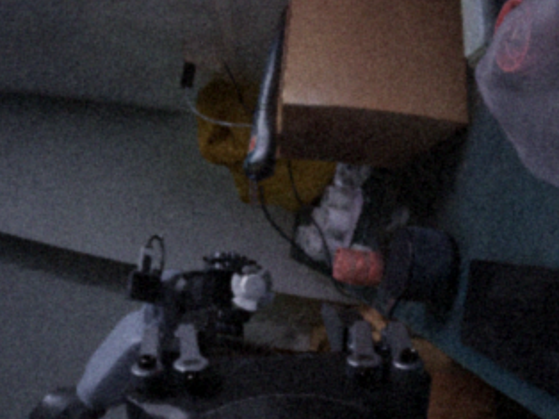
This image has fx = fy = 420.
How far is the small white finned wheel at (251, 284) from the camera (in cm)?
39.1
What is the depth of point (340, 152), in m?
0.551
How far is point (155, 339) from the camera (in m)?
0.136
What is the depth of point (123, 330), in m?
0.631
